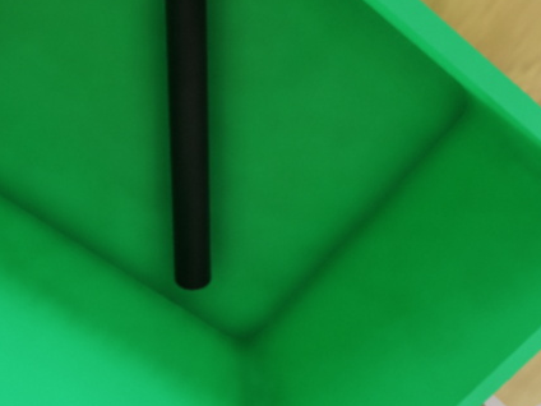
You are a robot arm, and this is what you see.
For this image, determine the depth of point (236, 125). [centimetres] about 21.2 centimetres
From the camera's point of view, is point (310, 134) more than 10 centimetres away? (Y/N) Y
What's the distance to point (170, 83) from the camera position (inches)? about 7.7 inches
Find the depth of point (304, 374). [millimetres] about 213 millimetres
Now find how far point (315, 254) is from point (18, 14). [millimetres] about 98 millimetres
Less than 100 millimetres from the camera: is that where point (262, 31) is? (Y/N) N
